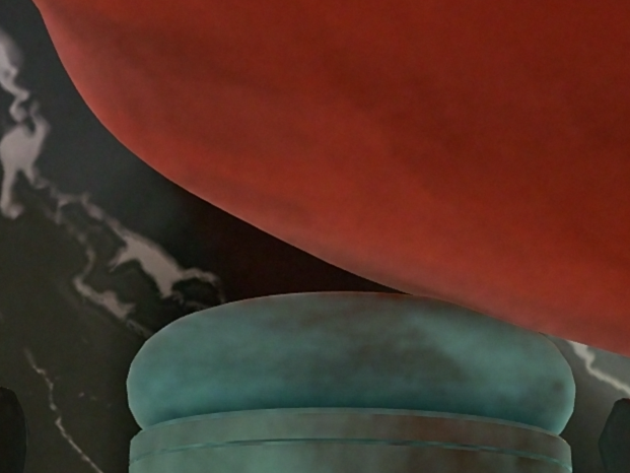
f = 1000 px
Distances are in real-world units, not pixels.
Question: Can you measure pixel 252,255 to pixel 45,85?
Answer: Approximately 61 millimeters

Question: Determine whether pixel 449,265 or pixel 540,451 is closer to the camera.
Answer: Pixel 449,265

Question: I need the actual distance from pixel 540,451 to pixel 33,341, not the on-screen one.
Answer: Approximately 118 millimeters

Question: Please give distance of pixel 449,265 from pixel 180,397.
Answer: Approximately 53 millimeters

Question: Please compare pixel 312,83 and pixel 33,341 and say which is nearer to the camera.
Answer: Pixel 312,83

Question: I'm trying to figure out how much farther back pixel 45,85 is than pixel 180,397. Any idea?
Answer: Approximately 74 millimeters

